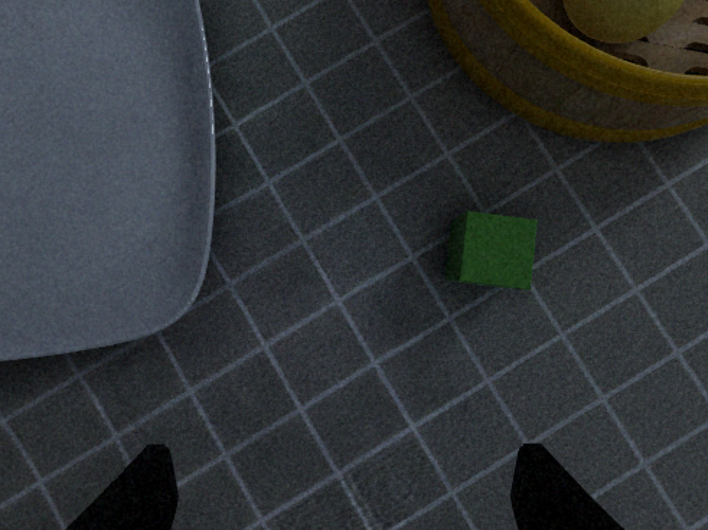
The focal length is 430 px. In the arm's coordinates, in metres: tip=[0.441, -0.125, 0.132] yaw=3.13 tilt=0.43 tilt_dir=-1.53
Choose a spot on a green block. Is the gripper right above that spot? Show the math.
Green block: at (508, 261)
Spot straight below the gripper: (349, 372)
Error right in the image: about 0.075 m
Error up in the image: about 0.060 m
Image right, in the arm's axes = (cos(yaw), sin(yaw)) = (cos(3.13), sin(3.13)) = (-1.000, 0.012)
Image up, in the arm's axes = (-sin(yaw), cos(yaw)) = (-0.012, -1.000)
Move = error right * image right + error up * image up = 0.075 * (-1.000, 0.012) + 0.060 * (-0.012, -1.000) = (-0.076, -0.059) m
Goal = tip + move = (0.441, -0.125) + (-0.076, -0.059) = (0.365, -0.184) m
Distance to move = sqrt((-0.076)^2 + (-0.059)^2) = 0.096 m
Lined up (within 0.02 m)? 0.096 >= 0.02, so no
